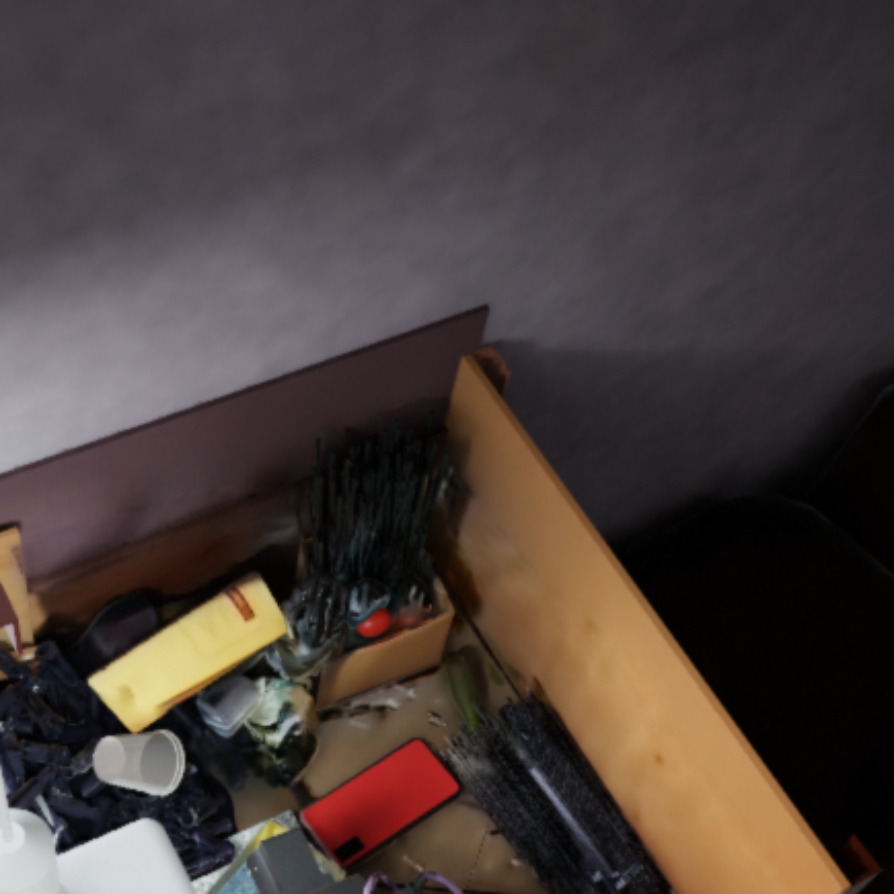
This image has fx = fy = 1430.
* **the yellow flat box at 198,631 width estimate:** 0.07 metres.
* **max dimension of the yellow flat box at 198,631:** 0.20 metres.
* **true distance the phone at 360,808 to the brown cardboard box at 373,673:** 0.15 metres.
